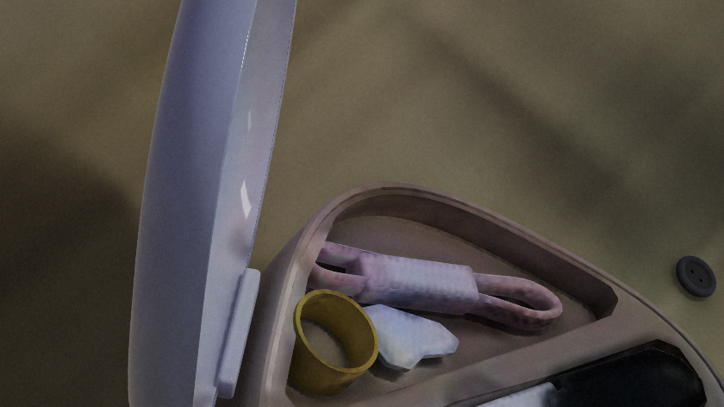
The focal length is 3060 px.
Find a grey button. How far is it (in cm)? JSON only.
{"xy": [692, 266], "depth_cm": 73.6}
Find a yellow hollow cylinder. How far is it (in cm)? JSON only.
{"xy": [358, 349], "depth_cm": 61.5}
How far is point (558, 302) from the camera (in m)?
0.650
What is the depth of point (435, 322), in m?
0.630
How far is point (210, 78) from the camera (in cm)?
50.0
